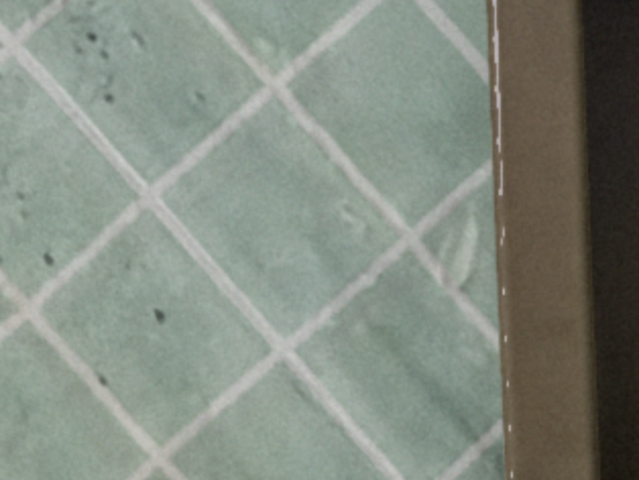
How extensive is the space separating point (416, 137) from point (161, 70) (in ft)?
0.20

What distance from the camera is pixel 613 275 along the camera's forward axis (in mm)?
275

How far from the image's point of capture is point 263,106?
27.4 centimetres

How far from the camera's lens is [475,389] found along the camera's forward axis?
0.27 metres

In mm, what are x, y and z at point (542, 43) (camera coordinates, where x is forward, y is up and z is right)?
(188, 31, 35)

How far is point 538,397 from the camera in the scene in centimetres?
18.4

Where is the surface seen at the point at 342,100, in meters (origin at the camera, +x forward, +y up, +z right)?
(0.276, 0.032, 0.005)

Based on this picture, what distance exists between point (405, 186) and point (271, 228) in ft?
0.11

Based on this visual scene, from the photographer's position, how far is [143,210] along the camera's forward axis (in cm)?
26.8

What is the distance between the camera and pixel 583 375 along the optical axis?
0.18 metres

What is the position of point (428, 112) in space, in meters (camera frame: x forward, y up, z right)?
(0.278, 0.030, 0.025)

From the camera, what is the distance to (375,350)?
271 mm

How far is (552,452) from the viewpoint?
0.602 feet

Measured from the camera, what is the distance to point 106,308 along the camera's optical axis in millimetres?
269
